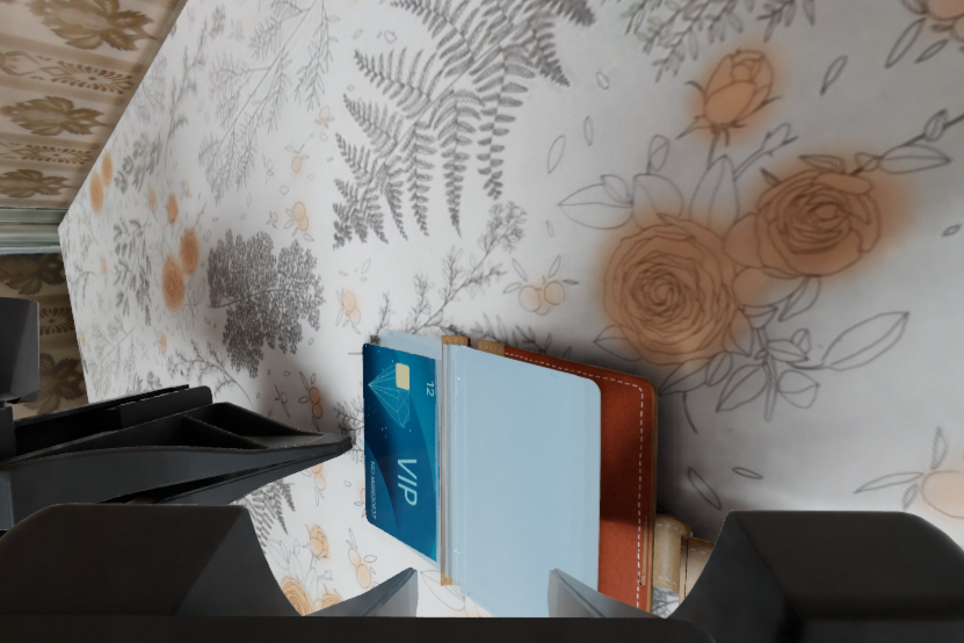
Checking alignment with the blue credit card located at (389, 483): does the arm go left or right?
[A] right
[B] left
[B]
What lateral offset separates pixel (705, 281) from the gripper's fingertips?
[A] left: 6.2 centimeters
[B] right: 6.2 centimeters
[B]
does the gripper need to shift right to line up with pixel (703, 426)
[A] Yes
[B] No
[A]
Along the gripper frame's vertical axis, how far is pixel (705, 281) from where the gripper points?
[A] up: 7.9 centimeters
[B] down: 7.9 centimeters
[A]
